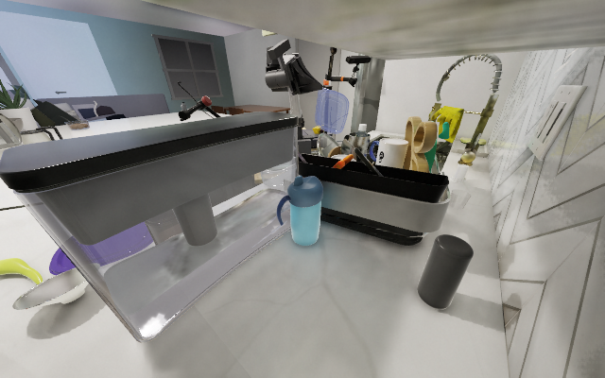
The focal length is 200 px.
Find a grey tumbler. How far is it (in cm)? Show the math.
Pixel: (436, 289)
Endpoints: (428, 305), (458, 237)
Apparent span = sqrt((458 - 428)^2 + (305 - 237)^2) = 74 px
Real span: about 11.8 cm
Distance = focal length * real span / apparent span = 200 * 11.8 / 74 = 31.9 cm
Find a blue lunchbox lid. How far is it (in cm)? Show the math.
Pixel: (337, 103)
Endpoints: (328, 132), (334, 90)
Apparent span = sqrt((334 - 328)^2 + (132 - 90)^2) = 42 px
Real span: about 15.2 cm
Distance = focal length * real span / apparent span = 200 * 15.2 / 42 = 72.4 cm
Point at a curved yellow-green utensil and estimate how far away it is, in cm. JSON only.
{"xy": [20, 268], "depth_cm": 36.9}
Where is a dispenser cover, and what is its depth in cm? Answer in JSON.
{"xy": [36, 171], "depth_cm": 15.2}
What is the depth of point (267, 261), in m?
0.395
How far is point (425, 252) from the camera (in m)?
0.410
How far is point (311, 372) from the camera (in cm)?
24.3
